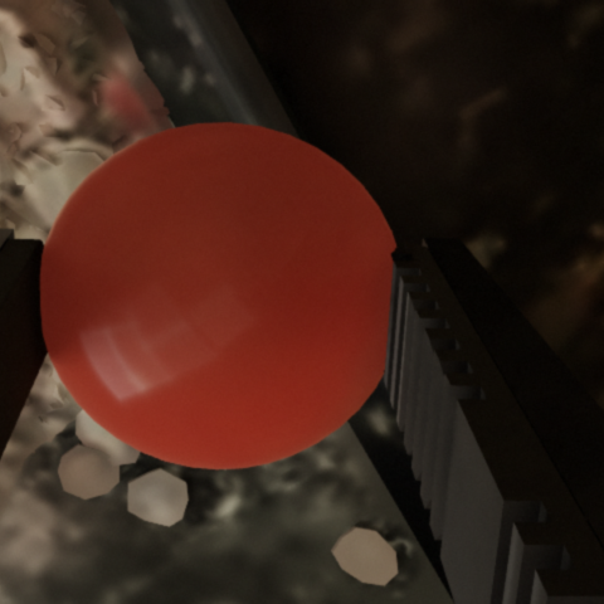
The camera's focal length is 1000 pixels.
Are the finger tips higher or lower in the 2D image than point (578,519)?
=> The finger tips are higher in the 2D image.
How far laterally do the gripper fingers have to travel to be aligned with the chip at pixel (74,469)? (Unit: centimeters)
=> For the chip at pixel (74,469): 3.2 centimeters to the left.
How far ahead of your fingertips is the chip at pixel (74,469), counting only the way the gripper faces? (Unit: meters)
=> About 0.086 meters, forward only.
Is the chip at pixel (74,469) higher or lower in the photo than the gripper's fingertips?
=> In the photo, the chip at pixel (74,469) appears lower than the gripper's fingertips.
